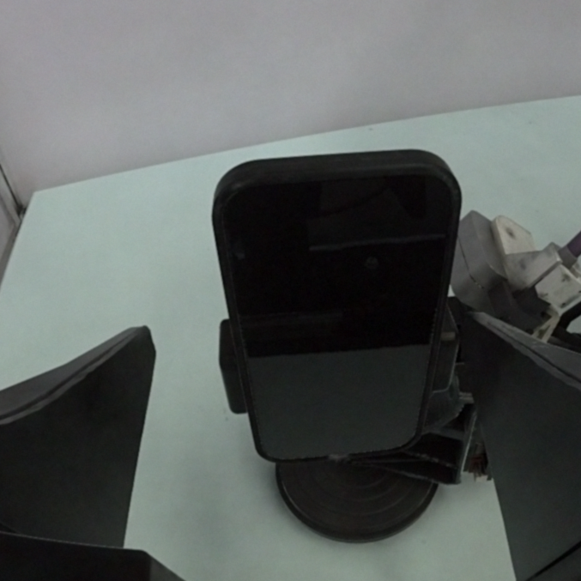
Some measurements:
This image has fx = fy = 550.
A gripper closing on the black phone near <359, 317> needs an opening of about 3 inches.
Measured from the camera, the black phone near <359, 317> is 7 inches away.
